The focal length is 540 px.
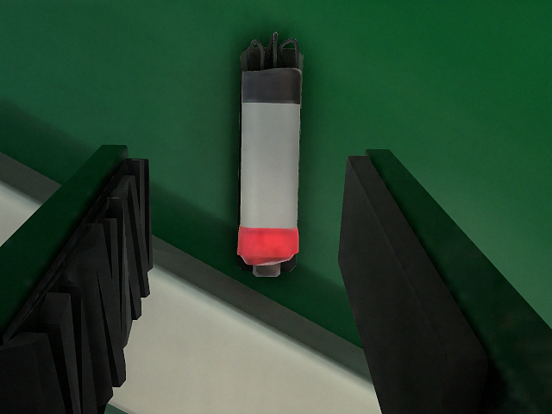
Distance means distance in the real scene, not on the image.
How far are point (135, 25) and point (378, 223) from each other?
12.7 cm

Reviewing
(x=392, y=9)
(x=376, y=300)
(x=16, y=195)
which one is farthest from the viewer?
(x=392, y=9)

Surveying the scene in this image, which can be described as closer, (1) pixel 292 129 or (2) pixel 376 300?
(2) pixel 376 300

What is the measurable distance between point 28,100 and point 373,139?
0.350ft

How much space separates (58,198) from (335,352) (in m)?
0.118

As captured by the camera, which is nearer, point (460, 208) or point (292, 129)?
point (292, 129)

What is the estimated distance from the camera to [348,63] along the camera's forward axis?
0.167 m

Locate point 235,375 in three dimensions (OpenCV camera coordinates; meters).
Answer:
(-0.011, 0.048, 0.153)

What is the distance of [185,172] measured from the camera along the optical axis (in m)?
0.170

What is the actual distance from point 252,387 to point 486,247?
8.8 cm

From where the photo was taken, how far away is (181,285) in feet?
0.488

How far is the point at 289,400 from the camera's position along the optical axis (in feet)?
0.510

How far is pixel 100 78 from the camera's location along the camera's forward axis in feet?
0.539

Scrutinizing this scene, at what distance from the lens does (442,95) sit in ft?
0.555

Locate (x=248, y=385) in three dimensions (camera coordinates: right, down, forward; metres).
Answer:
(-0.008, 0.051, 0.154)

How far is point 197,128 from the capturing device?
168 mm

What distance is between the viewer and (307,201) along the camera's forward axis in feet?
0.567

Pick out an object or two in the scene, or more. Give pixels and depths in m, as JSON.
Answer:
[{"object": "silver battery module", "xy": [260, 77], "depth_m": 0.151}]
